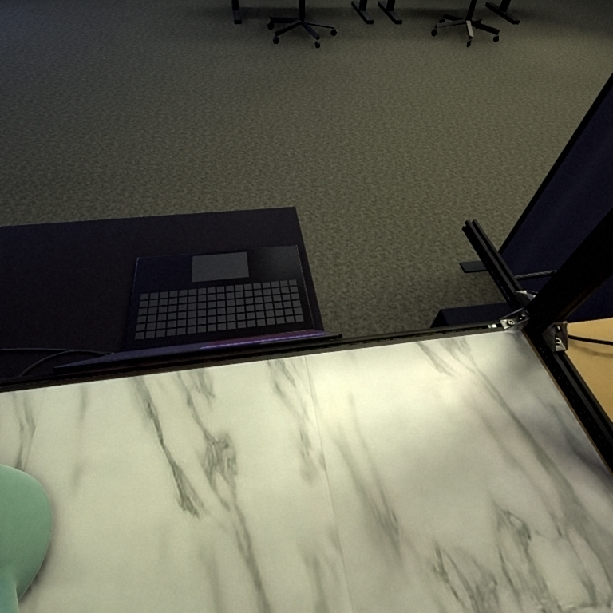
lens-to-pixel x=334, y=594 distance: 32.4 cm
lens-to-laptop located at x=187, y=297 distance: 74.7 cm
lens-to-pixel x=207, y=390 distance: 43.4 cm
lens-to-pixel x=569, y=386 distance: 44.5 cm
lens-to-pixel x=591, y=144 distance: 112.6 cm
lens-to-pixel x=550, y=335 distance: 46.5 cm
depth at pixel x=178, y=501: 36.3 cm
